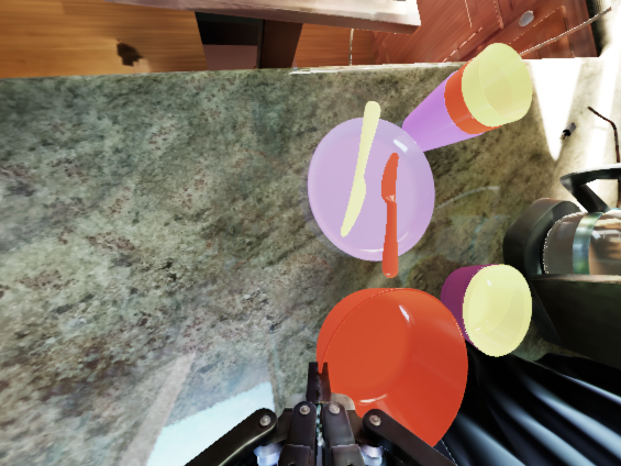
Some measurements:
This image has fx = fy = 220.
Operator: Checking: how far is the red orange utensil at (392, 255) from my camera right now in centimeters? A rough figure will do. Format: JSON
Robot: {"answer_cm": 27}
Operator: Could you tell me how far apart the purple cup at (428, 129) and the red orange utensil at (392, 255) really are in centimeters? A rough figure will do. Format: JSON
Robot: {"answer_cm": 16}
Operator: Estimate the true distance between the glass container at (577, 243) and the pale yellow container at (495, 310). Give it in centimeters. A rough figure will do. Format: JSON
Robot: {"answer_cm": 15}
